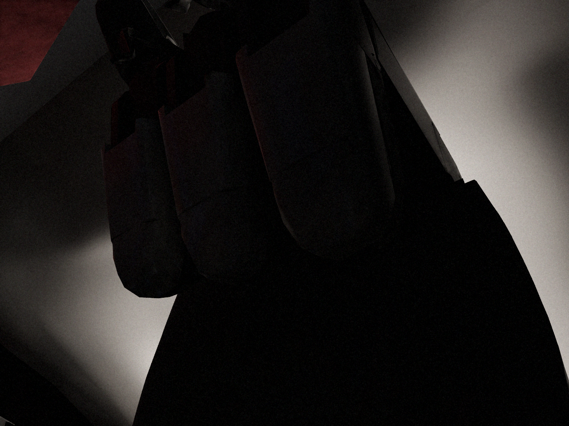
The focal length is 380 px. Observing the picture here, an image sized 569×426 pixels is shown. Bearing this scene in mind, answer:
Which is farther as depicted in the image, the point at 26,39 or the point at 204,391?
the point at 26,39

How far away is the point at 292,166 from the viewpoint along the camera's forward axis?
0.045 meters

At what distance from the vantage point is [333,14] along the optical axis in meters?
0.046

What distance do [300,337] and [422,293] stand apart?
2.4 centimetres

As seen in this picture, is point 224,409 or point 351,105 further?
point 224,409

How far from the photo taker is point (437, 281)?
63 millimetres

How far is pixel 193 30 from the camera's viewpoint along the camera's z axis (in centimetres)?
7.3

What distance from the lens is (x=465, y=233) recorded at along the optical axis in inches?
2.64

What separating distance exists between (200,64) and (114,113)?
2.5cm

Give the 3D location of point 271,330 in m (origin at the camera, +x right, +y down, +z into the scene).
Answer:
(-0.003, 0.024, 0.078)

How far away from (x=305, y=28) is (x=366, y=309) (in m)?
0.046

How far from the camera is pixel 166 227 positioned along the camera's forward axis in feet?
0.213

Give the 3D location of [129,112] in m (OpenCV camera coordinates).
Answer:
(-0.034, -0.022, 0.083)

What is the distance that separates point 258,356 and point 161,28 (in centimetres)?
10.9

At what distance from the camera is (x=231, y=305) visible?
0.091 meters

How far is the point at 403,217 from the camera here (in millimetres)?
76

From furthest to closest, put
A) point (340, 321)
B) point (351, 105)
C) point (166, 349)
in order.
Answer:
point (166, 349), point (340, 321), point (351, 105)

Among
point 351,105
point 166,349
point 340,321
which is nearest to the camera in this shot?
point 351,105

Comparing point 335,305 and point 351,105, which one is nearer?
point 351,105

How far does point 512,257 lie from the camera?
0.209 ft

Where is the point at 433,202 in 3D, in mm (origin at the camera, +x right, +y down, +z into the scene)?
(29, -2, 75)

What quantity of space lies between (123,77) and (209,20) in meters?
0.065

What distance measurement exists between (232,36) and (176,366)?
2.79 inches
